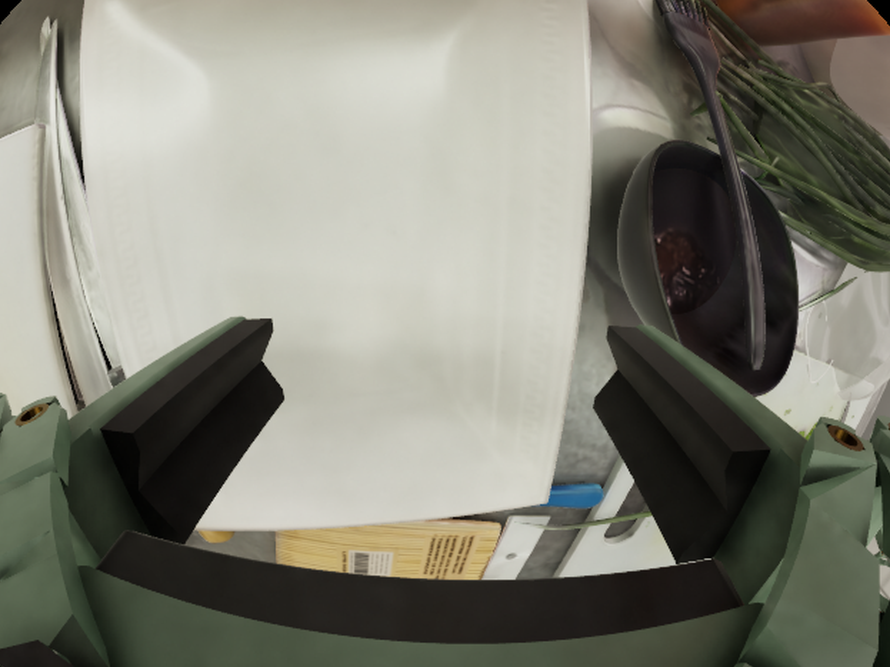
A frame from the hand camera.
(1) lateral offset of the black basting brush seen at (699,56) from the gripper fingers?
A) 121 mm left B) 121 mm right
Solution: B
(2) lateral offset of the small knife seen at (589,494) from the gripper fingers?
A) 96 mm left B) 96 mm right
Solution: B
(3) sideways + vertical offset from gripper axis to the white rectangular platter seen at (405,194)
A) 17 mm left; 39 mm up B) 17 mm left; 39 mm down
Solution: A
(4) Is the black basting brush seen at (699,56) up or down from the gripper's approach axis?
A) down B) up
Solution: B
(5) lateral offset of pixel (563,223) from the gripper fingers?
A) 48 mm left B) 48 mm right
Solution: B
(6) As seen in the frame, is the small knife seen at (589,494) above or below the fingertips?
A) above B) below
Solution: B
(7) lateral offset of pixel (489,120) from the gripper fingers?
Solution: 17 mm right
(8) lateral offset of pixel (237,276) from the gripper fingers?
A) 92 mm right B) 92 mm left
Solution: B
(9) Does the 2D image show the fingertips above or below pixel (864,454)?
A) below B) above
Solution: B
